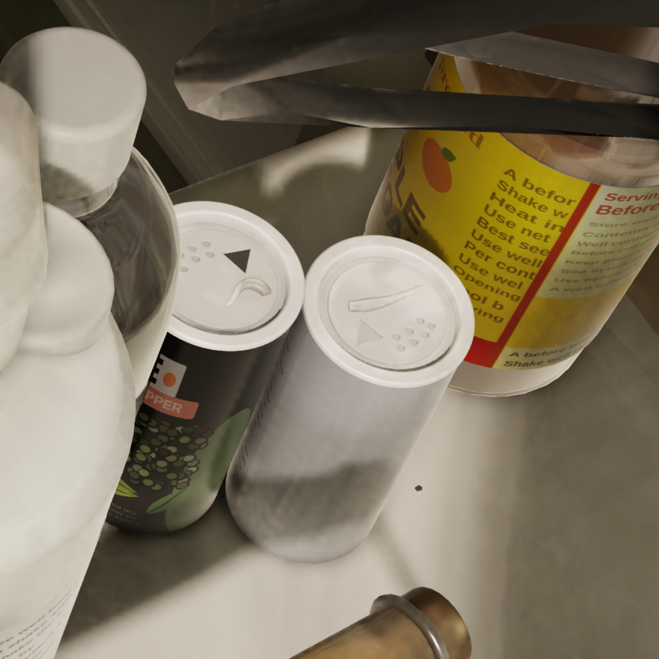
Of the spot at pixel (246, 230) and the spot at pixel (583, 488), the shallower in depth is the spot at pixel (246, 230).
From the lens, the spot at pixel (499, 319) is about 60.8cm away.
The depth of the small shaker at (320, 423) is 55.2cm.
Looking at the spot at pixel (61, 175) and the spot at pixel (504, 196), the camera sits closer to the spot at pixel (61, 175).
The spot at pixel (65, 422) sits 37.2cm from the camera.
